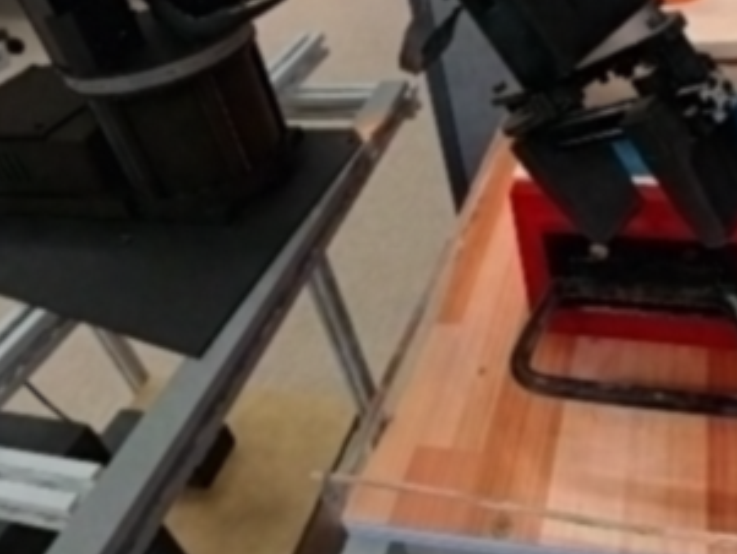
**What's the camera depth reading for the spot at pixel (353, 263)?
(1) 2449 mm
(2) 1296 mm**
(2) 1296 mm

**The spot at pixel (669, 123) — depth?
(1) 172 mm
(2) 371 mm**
(1) 172 mm

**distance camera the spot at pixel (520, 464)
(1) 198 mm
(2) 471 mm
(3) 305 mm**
(3) 305 mm

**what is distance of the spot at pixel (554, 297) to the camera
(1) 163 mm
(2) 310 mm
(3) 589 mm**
(2) 310 mm

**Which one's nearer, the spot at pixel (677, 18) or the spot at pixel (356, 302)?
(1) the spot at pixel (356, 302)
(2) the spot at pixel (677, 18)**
(2) the spot at pixel (677, 18)

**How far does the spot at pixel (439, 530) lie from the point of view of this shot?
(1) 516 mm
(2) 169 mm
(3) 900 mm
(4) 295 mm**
(4) 295 mm

